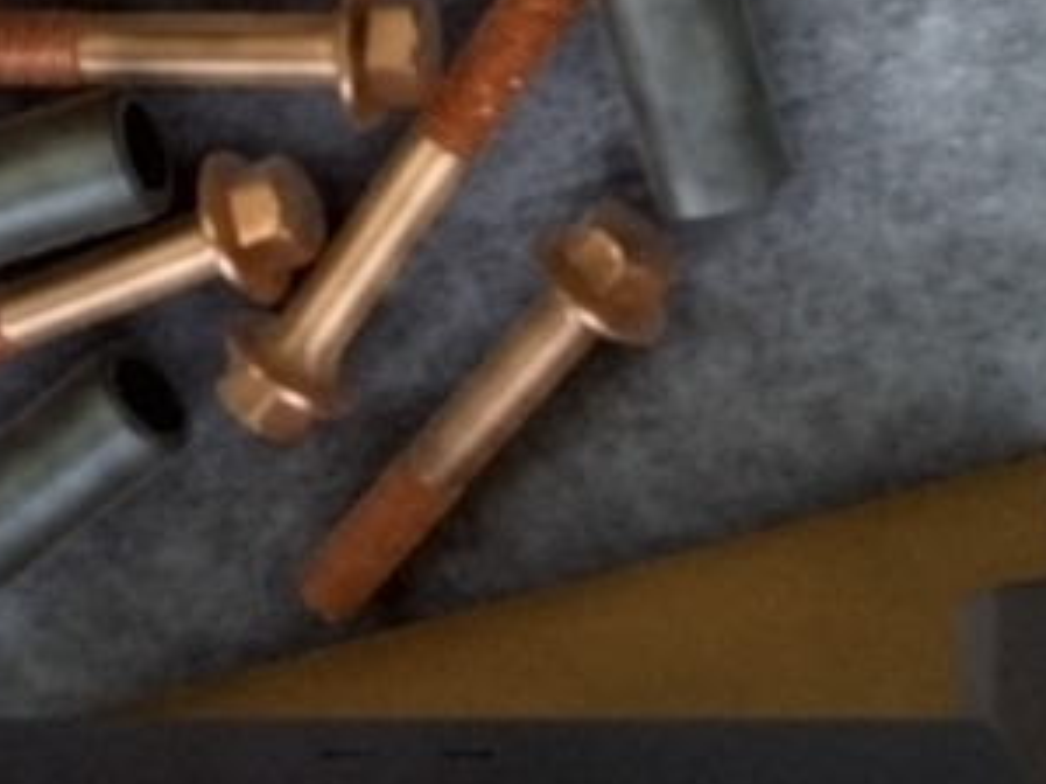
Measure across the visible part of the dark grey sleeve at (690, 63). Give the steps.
Physical size ≈ 1.8 cm
Opposite edges: (620, 85), (755, 43)
Apparent size = sqrt((755 - 620)^2 + (85 - 43)^2) = 141 px
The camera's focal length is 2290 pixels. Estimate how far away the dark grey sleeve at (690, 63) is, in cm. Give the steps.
Distance from the camera = focal length * physical size / apparent size = 2290 * 1.8 / 141 = 29.2 cm
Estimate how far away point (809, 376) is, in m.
0.31
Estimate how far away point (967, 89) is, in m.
0.29
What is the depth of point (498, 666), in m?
0.30
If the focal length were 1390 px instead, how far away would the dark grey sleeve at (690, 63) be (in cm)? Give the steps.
Distance from the camera = focal length * physical size / apparent size = 1390 * 1.8 / 141 = 17.7 cm
